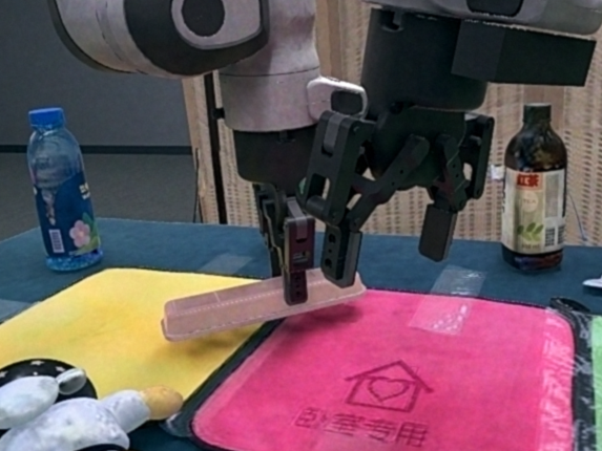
The pink mat located at (332, 387) sits 522 millimetres from the camera.
By my estimate, the dark brown bottle located at (539, 165) is 665 millimetres from the camera.
The photo places the clear blue bottle located at (56, 179) at a depth of 820 millimetres.
The segment joining the long pink box located at (239, 313) and the pink mat located at (332, 387) has a length of 123 millimetres.
